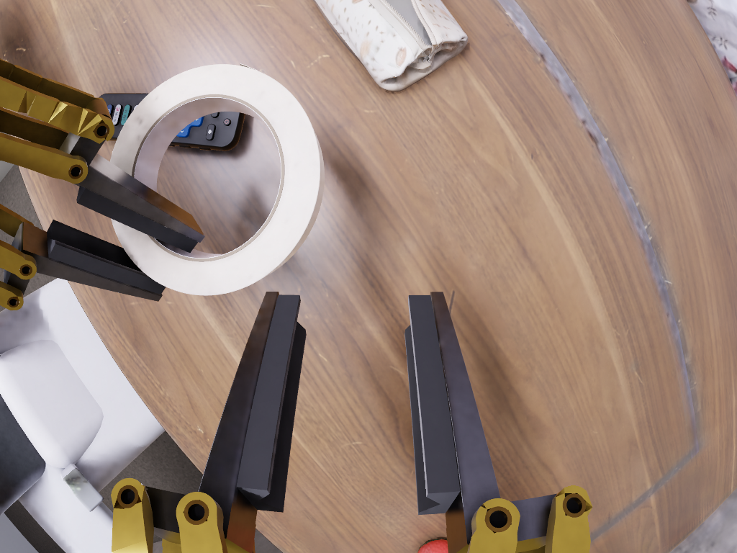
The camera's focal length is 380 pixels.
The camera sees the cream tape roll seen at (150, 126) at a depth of 15.8 centimetres.
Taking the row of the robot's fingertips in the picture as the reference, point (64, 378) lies below it.
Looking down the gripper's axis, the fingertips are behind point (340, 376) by 8.3 centimetres.
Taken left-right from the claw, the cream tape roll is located 10.3 centimetres left.
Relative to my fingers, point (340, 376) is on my left.
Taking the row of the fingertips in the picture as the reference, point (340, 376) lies below it.
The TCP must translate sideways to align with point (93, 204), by 10.7 centimetres left.
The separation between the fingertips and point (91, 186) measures 11.6 centimetres.
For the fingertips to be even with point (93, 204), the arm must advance 2.1 centimetres.
